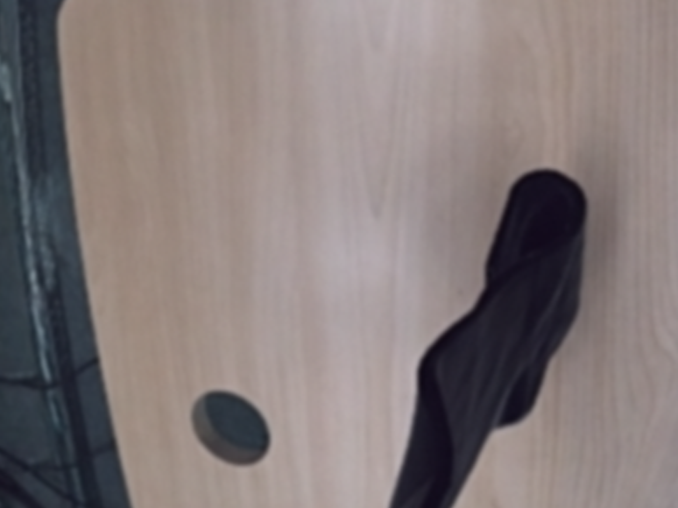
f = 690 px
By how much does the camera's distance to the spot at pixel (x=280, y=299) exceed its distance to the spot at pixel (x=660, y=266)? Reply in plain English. 6.3 cm.
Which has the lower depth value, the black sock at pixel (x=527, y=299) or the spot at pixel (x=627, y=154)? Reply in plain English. The black sock at pixel (x=527, y=299), by the look of it.
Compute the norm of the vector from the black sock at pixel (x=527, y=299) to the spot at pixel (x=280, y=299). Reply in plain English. About 15.4 cm, straight-line.
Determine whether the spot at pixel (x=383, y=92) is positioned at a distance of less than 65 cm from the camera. yep
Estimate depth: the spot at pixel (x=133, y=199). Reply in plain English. I'd say 35.1 cm.
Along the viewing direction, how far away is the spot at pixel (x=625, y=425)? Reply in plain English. About 30.4 cm from the camera.
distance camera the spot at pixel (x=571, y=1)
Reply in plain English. 25.7 cm from the camera.
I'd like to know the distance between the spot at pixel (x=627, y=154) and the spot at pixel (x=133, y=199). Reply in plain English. Around 24.3 cm.
